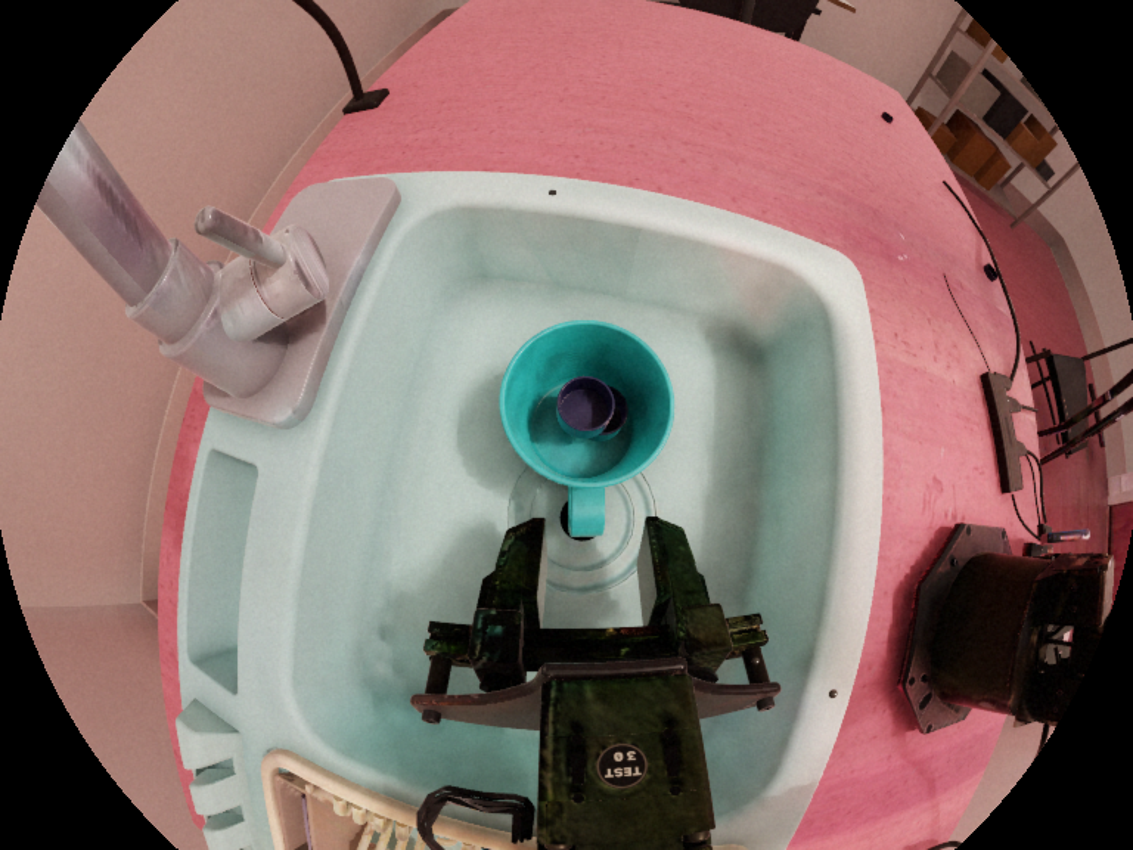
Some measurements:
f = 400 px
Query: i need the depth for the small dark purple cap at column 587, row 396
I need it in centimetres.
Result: 16.3 cm or so.
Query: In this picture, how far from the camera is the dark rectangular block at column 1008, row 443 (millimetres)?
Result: Maybe 184 mm.
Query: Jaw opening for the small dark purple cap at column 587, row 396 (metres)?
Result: Roughly 0.023 m.
